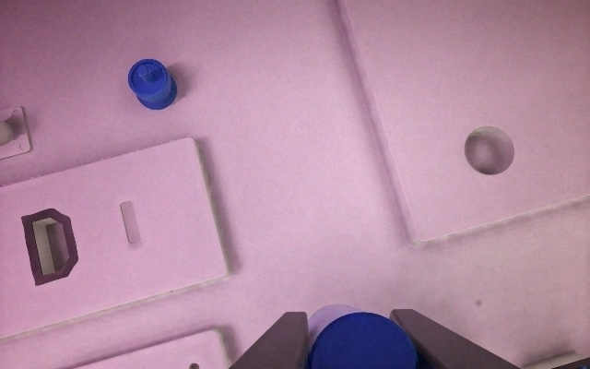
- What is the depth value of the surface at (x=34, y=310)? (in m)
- The camera is 0.191 m from the surface at (x=34, y=310).
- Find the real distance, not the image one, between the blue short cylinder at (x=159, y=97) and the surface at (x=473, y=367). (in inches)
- About 6.0 in apart.
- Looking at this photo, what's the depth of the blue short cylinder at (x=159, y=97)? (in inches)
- Maybe 7.9 in.
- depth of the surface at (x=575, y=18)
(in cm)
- Depth: 20.5 cm.
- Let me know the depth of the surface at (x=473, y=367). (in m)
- Depth: 0.078 m.
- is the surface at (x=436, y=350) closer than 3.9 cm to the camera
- Nope.
